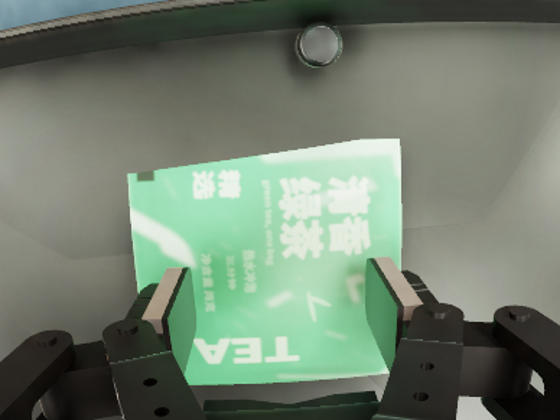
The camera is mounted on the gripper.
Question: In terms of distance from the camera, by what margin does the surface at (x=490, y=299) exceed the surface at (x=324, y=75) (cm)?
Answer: 2.9 cm

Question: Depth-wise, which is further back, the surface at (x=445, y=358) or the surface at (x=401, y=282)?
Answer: the surface at (x=401, y=282)

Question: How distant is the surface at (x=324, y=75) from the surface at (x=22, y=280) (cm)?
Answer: 12.9 cm

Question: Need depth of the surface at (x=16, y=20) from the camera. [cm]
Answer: 14.7 cm

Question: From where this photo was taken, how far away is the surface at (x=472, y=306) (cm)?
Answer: 18.0 cm

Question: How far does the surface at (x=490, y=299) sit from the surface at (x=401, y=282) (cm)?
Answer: 6.9 cm

